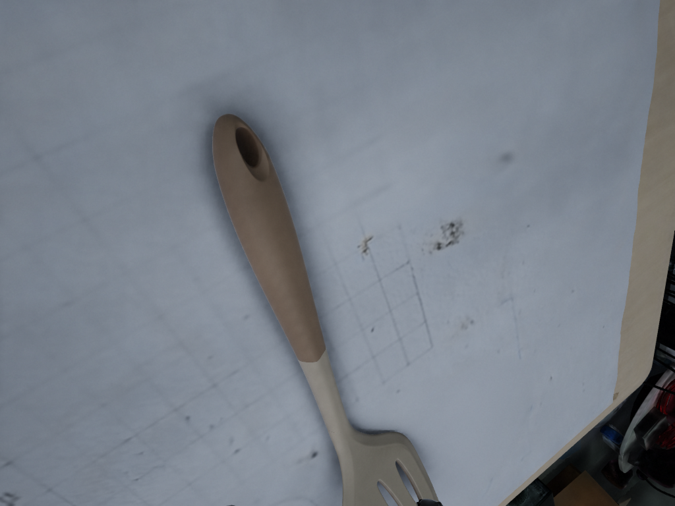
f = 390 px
i need the depth for the slotted spatula at column 234, row 138
A rough figure will do.
13 cm.

Is it the case that point column 53, row 253 lies farther from the camera than point column 440, row 505? (yes/no)
Yes.

what depth is point column 412, row 410 at
A rough figure will do.
27 cm.

Measured from the camera, is point column 182, row 217 farther than point column 444, row 462? (yes/no)
No.

Say the depth of point column 658, row 91. A rough figure will do.
30 cm.

how far away is point column 89, row 192 from the camera in this shot
A rough figure will do.
13 cm.

How far apart, point to point, are the slotted spatula at column 234, row 138 and point column 89, row 192? A rough figure will do.
5 cm.

